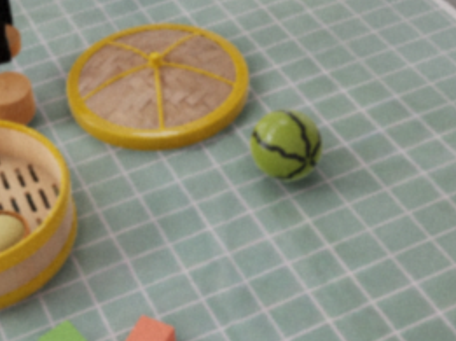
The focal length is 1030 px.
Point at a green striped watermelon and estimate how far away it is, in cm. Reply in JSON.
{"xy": [280, 142], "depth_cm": 106.7}
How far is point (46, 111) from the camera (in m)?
1.24
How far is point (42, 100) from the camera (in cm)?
125.8
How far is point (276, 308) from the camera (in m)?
0.98
